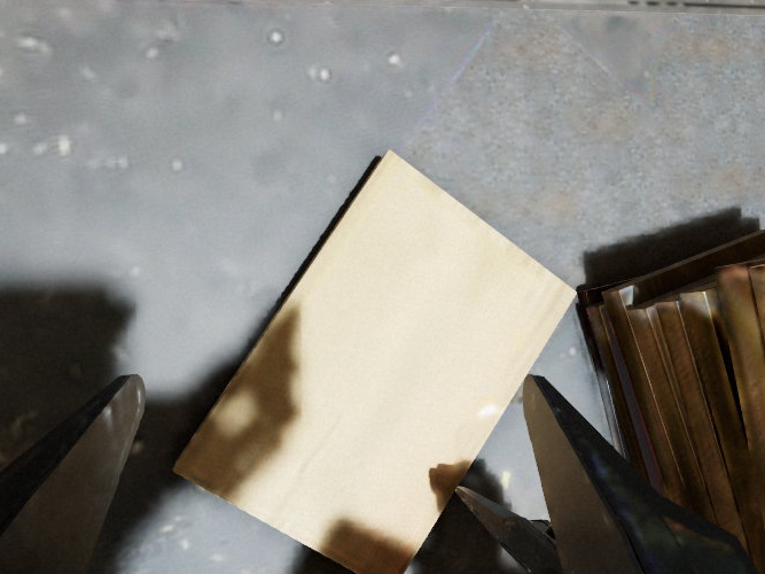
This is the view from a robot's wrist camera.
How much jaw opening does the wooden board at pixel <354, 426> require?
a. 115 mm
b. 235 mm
a
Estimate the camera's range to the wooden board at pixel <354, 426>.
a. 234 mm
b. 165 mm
a
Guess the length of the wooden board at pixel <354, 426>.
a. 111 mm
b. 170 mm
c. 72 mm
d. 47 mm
b
